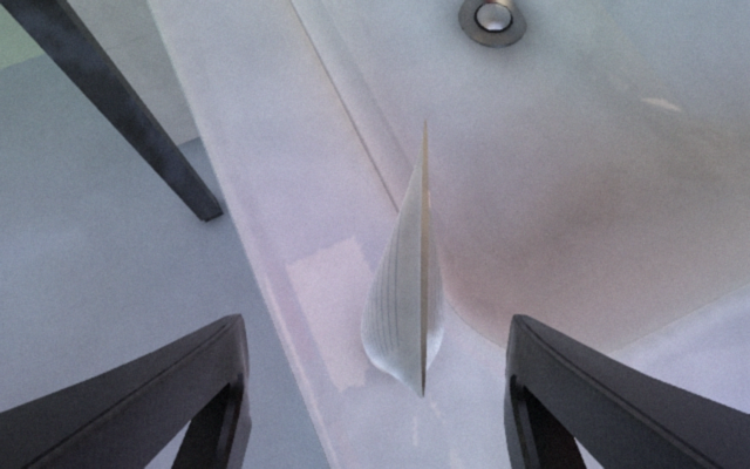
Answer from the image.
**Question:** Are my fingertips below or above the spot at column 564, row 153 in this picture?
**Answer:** below

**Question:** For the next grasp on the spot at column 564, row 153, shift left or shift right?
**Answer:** right

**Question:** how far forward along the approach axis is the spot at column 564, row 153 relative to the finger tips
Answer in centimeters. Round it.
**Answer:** 29 centimeters

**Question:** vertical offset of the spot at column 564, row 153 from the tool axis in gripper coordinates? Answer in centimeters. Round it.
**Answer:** 4 centimeters down

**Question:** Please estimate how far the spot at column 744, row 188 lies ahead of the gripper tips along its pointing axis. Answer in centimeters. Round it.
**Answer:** 23 centimeters

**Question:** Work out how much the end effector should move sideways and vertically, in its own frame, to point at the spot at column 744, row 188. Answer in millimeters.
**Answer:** 246 millimeters to the right, 50 millimeters down

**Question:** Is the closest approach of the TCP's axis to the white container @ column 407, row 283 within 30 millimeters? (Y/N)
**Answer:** Y

